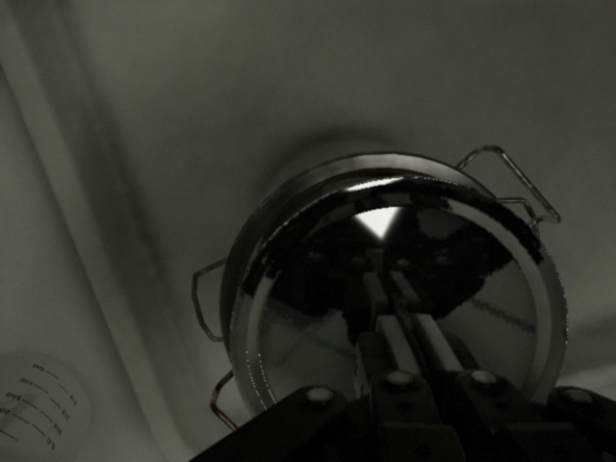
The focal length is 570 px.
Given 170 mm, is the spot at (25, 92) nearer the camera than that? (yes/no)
No

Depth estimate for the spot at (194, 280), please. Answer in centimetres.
21 cm

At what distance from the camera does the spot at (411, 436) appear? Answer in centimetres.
9 cm

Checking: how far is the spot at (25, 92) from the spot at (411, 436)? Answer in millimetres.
202 mm

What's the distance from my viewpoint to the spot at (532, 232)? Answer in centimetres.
16 cm

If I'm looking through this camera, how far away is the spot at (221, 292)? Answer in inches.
7 in

